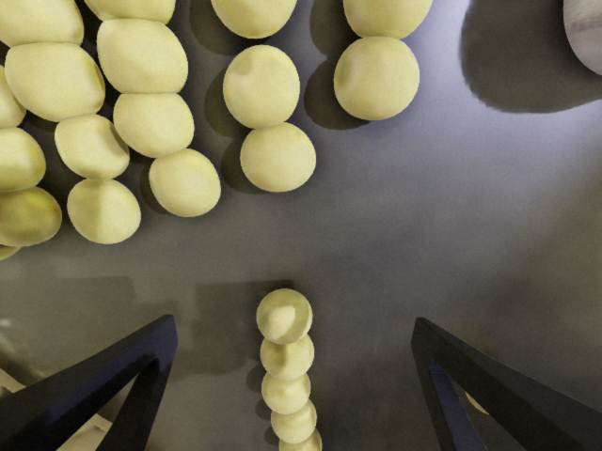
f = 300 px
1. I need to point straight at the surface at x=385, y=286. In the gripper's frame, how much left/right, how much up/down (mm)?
54 millimeters right; 26 millimeters down
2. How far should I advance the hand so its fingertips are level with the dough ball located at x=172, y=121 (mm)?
43 millimeters
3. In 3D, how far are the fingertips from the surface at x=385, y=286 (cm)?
8.6 centimeters
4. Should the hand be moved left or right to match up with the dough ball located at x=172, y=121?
left
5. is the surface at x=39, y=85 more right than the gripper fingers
nope
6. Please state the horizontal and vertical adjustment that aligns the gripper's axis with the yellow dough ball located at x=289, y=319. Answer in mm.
4 millimeters left; 31 millimeters down
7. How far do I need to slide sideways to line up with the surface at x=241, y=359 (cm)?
3.9 centimeters left
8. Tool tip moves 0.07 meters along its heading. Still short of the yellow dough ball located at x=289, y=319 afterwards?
nope
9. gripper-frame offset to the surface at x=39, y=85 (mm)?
96 millimeters left; 84 millimeters up; 39 millimeters forward
